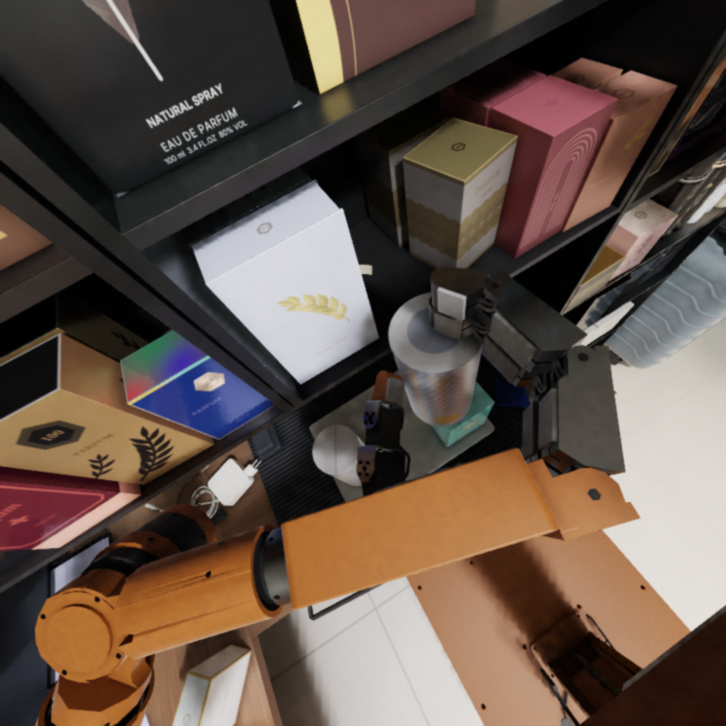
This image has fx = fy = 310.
the rose pink box near (547, 126)/the white box near (275, 256) farther from lens = The rose pink box
the rose pink box near (547, 126) to the dark red box near (83, 523) dist = 0.68 meters
which nearer the peach box near (630, 117) vs the point at (319, 194) = The point at (319, 194)
Euclidean the white box near (275, 256)–the peach box near (630, 117) = 0.41 meters
farther-by the point at (403, 588) vs the dark red box near (83, 523) = 0.83 meters
depth at the point at (637, 537) = 1.14 meters
spatial distance the point at (403, 588) to the point at (448, 293) = 1.37 meters
